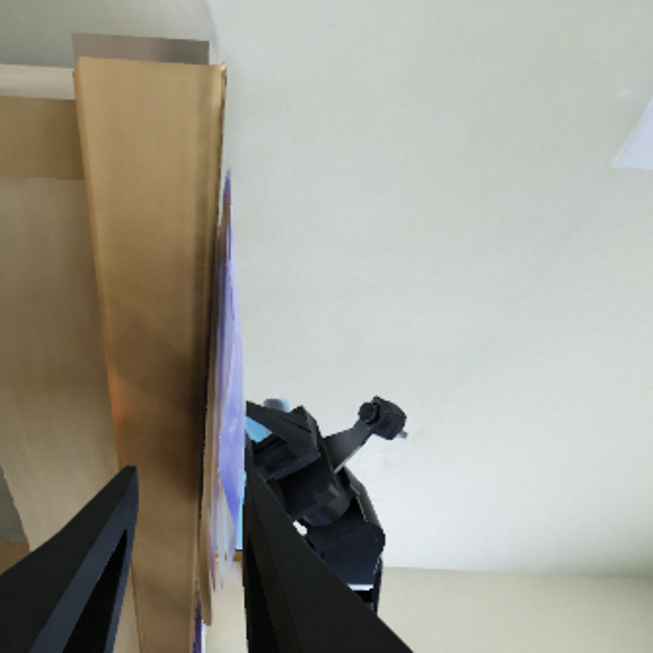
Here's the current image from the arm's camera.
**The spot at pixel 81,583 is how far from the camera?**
5.3 cm.

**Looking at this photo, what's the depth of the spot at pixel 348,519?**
37.5 cm.

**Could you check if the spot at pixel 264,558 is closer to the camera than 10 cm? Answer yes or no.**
Yes.

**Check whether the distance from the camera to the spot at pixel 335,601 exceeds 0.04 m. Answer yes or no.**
Yes.

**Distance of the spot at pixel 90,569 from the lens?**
5.7 cm.

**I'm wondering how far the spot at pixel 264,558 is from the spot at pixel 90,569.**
3.0 cm.

